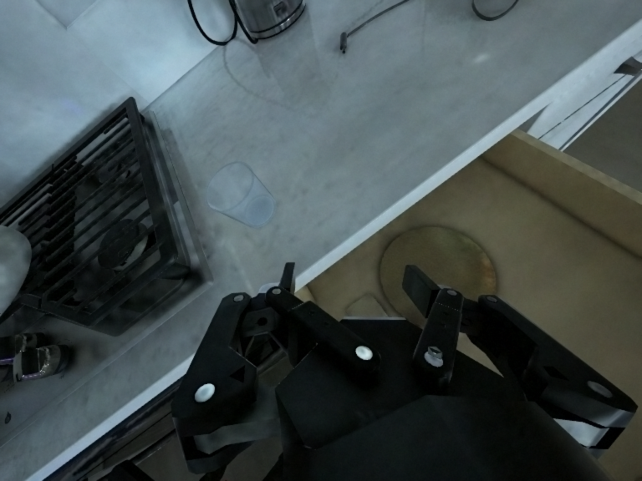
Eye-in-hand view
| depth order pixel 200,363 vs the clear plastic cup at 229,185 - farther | The clear plastic cup at 229,185 |
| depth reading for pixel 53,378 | 30.0 cm |
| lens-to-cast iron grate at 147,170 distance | 33.6 cm |
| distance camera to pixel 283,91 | 36.9 cm |
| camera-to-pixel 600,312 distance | 28.5 cm |
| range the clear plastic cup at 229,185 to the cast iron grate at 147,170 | 18.1 cm |
